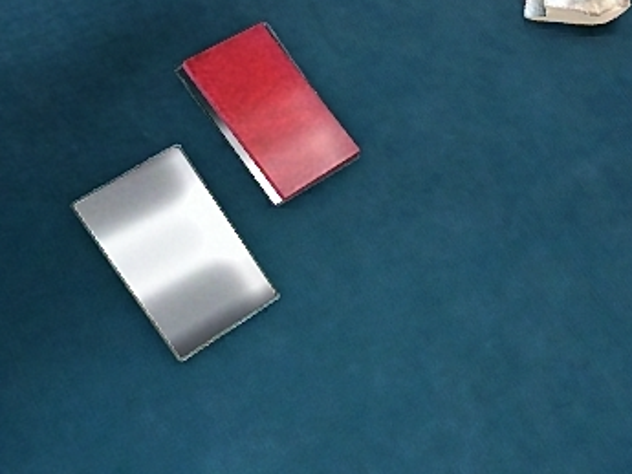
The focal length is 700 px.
[request] Which one is less deep in the scene, the surface at [623, 211] or the surface at [11, 172]?
[reply] surface at [11, 172]
[request] Give me the direct distance from the surface at [152, 458] to the red box @ [290, 136]. (Unit: mm) Just the number.
[reply] 225
[request] Please compute the straight-line distance between the surface at [257, 260] and the surface at [623, 211]. (Unit: mm) Just the number.
[reply] 286
[request] farther from camera: the surface at [152, 458] than the surface at [211, 127]?
[reply] no
[request] Could you estimate how far the red box @ [290, 136] is from the camera, in mm? Just the number.
[reply] 485
[request] How far away from the viewer does the surface at [257, 260] sit, in mm? Just the number.
[reply] 465
[request] What's farther from the viewpoint: the surface at [389, 81] or the surface at [43, 237]?
[reply] surface at [389, 81]
[request] Please give distance of the surface at [389, 81] from the surface at [11, 172]. (Unit: mm) Just the number.
[reply] 268
